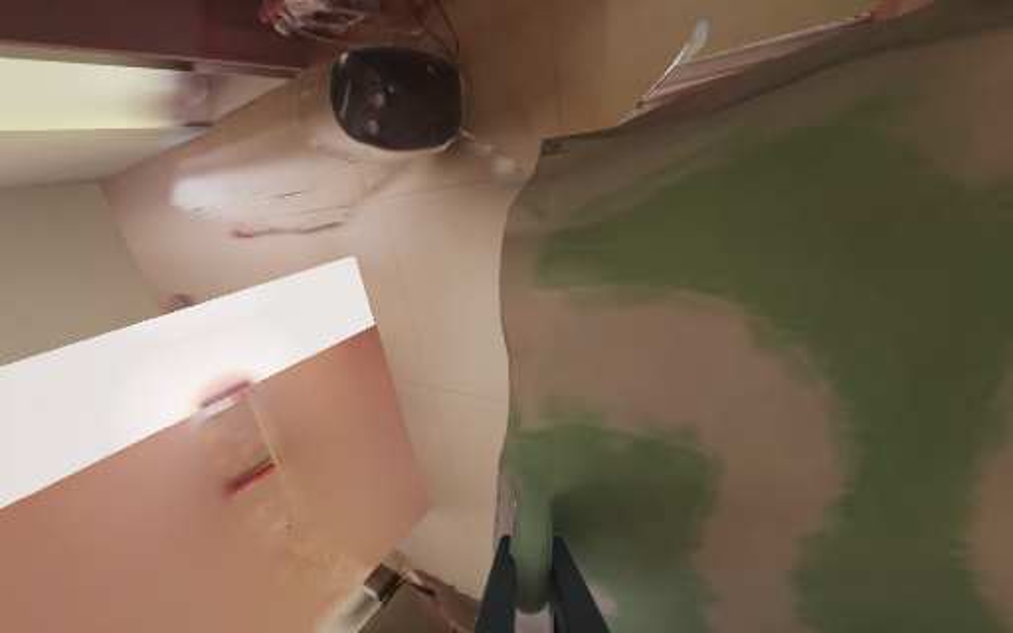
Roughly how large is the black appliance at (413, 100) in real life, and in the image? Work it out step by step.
Real span ≈ 36.4 cm
Edges: (328, 100), (462, 100)
Apparent span = 462 − 328 = 134 px
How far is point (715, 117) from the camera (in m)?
0.07
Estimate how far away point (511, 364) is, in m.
0.10
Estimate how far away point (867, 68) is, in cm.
5.9
